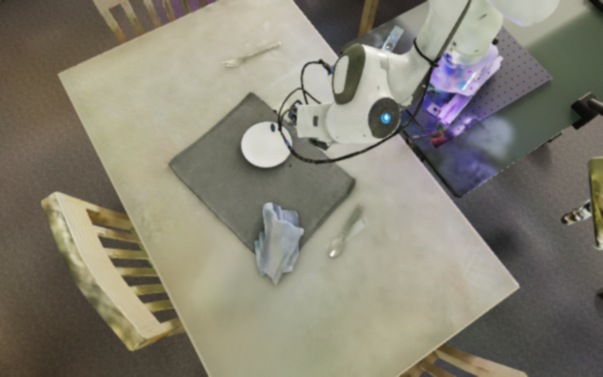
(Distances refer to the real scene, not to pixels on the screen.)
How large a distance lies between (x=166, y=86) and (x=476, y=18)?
33.87 inches

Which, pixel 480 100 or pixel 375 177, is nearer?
pixel 375 177

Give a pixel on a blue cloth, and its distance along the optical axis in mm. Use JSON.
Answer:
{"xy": [285, 251], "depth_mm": 1004}

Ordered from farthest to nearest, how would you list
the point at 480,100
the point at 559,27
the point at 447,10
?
the point at 559,27 → the point at 480,100 → the point at 447,10

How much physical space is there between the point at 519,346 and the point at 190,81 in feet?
5.396

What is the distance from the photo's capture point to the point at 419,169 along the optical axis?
44.27 inches

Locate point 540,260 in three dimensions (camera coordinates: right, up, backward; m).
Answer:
(1.067, -0.322, -1.802)

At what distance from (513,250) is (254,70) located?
4.593ft

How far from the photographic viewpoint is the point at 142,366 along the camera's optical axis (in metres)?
1.632

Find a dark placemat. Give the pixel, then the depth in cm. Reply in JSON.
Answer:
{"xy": [220, 151], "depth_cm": 113.3}

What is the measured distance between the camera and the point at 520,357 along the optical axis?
1.661 metres

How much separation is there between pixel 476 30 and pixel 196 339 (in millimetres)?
988

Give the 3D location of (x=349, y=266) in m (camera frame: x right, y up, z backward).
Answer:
(0.121, -0.198, -1.028)

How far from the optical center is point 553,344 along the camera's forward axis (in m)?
1.680

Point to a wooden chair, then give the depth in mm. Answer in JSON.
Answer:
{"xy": [134, 315], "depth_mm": 885}

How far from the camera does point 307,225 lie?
1.061 metres

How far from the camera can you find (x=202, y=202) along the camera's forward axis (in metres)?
1.083

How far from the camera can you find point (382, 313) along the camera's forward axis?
3.244 feet

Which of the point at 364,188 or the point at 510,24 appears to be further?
the point at 510,24

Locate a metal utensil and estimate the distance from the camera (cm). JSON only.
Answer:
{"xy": [236, 60], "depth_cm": 124.2}

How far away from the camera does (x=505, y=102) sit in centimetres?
121.9
